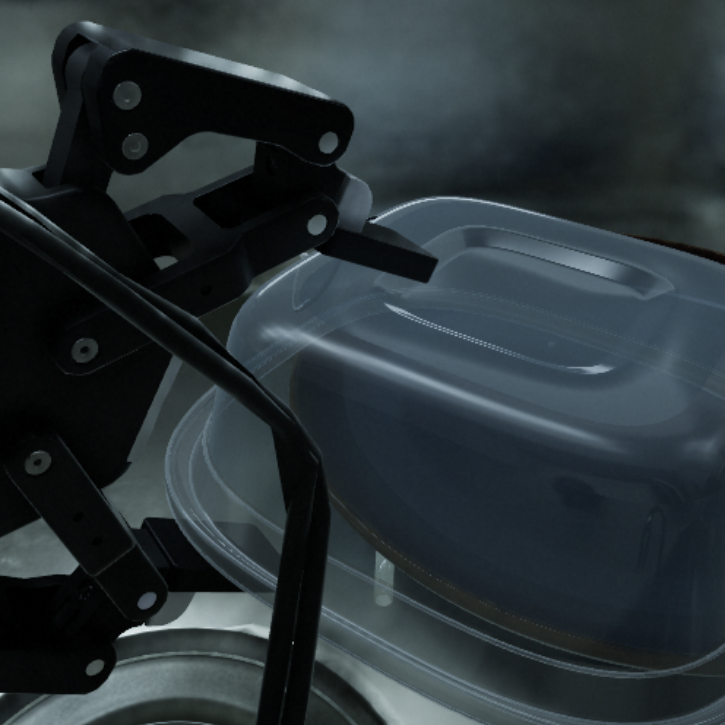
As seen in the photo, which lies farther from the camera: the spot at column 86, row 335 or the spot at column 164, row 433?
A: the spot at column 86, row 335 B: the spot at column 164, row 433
B
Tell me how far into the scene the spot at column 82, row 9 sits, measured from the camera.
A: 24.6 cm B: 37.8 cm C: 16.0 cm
B
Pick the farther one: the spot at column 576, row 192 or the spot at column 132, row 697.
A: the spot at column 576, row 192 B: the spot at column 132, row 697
A
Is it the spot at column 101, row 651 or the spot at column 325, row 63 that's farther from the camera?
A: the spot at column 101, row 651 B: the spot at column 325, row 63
B
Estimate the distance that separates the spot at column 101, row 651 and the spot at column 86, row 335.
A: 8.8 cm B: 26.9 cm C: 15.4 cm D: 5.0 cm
A
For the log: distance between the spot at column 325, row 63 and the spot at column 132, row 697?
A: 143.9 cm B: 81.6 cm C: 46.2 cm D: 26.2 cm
D
